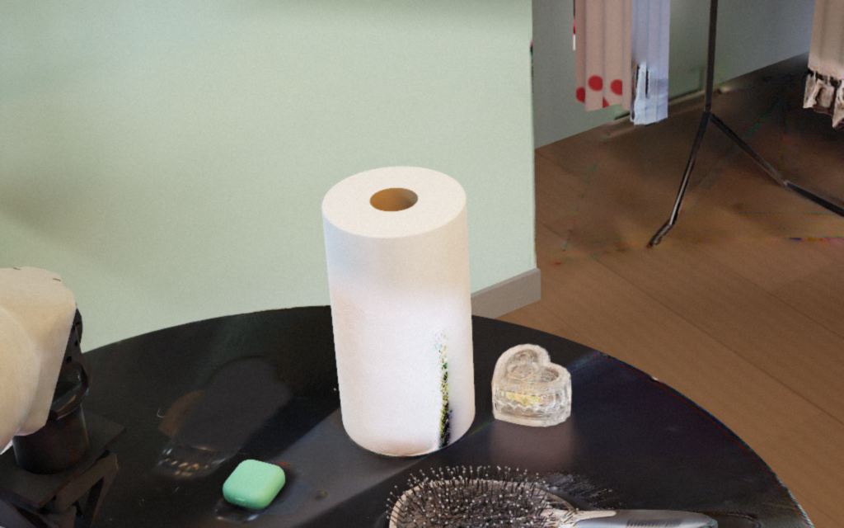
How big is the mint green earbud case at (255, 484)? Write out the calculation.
Real size ~ 4.6 cm
Opposite edges: (229, 477), (279, 491)
Apparent size = sqrt((279 - 229)**2 + (491 - 477)**2) = 52 px
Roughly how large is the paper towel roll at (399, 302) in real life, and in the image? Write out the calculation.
Real size ~ 26.0 cm
Opposite edges: (392, 166), (407, 456)
Apparent size = sqrt((407 - 392)**2 + (456 - 166)**2) = 290 px
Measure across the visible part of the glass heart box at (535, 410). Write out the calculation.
Real size ~ 7.2 cm
Opposite edges: (493, 411), (571, 410)
Apparent size = sqrt((571 - 493)**2 + (411 - 410)**2) = 78 px
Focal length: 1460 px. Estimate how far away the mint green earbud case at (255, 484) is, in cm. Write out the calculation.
Distance = focal length * real size / apparent size = 1460 * 4.6 / 52 = 129.2 cm
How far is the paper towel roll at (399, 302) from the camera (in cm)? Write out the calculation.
Distance = focal length * real size / apparent size = 1460 * 26.0 / 290 = 130.9 cm
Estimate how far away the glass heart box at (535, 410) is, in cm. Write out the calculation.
Distance = focal length * real size / apparent size = 1460 * 7.2 / 78 = 134.8 cm
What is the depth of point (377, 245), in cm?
120.8
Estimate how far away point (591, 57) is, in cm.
272.4
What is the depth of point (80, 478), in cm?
115.2
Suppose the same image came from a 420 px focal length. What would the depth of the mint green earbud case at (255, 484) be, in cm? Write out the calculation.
Distance = focal length * real size / apparent size = 420 * 4.6 / 52 = 37.2 cm
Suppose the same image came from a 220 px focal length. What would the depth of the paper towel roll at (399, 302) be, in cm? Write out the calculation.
Distance = focal length * real size / apparent size = 220 * 26.0 / 290 = 19.7 cm
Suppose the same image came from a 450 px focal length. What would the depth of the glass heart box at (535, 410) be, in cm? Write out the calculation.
Distance = focal length * real size / apparent size = 450 * 7.2 / 78 = 41.5 cm
